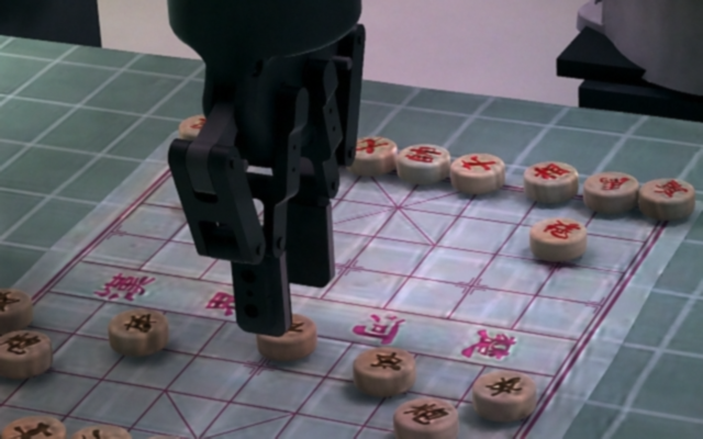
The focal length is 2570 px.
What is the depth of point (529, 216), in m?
1.160
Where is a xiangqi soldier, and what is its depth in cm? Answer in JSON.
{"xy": [504, 386], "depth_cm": 100.4}
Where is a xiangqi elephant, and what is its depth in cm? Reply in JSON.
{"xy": [560, 187], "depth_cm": 116.3}
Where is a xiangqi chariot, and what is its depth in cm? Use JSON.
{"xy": [669, 204], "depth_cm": 114.1}
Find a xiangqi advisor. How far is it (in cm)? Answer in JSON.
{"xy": [483, 173], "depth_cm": 117.5}
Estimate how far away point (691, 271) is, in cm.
110.8
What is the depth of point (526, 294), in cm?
109.5
